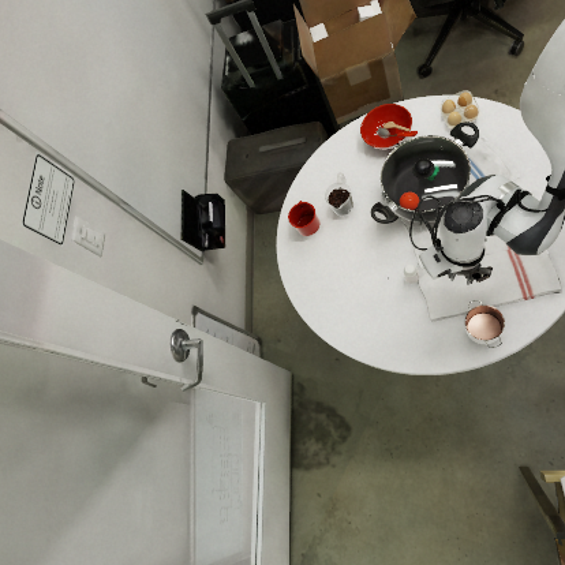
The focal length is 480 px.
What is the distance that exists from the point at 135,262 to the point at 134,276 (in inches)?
1.81

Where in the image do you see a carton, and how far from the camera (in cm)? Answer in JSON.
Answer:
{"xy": [359, 70], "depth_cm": 168.6}

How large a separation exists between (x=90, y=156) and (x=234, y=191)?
1.008 m

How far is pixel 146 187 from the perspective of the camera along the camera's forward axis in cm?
156.9

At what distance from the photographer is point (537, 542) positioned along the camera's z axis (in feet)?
5.529

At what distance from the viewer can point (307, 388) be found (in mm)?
2126

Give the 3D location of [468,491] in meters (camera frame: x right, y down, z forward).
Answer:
(0.695, 0.785, 1.799)

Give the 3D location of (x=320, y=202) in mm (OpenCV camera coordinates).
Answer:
(123, -265, 1592)

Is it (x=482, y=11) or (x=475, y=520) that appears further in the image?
(x=482, y=11)

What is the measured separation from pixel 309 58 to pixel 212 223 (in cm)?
69.5

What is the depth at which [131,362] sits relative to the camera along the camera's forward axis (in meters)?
1.098

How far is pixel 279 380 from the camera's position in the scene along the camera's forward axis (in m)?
2.029

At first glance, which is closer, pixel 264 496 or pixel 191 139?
pixel 264 496

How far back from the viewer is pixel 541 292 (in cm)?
127.1

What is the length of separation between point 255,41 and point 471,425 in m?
1.784

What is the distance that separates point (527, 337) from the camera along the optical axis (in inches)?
49.57

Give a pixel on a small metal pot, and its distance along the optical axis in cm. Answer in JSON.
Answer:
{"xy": [490, 325], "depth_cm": 129.7}

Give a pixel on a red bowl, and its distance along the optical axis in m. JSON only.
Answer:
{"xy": [370, 138], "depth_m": 1.591}

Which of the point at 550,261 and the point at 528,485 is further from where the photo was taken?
the point at 528,485

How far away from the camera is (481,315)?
1312 mm

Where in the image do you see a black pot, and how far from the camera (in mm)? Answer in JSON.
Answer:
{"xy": [388, 208], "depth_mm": 1395}
